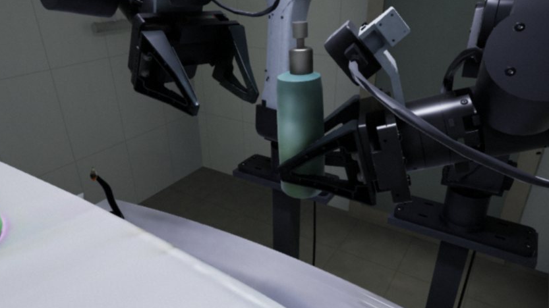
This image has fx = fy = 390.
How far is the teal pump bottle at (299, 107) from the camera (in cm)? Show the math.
Actual span ≈ 6.2 cm
Endpoints: (298, 75), (301, 151)
Span in the image = sqrt((301 - 298)^2 + (151 - 75)^2) = 76 px
Depth = focal length * actual span / span in the image = 390 * 6.2 / 76 = 31.8 cm
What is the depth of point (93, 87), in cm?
191.0
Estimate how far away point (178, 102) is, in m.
0.369
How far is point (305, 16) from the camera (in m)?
0.623
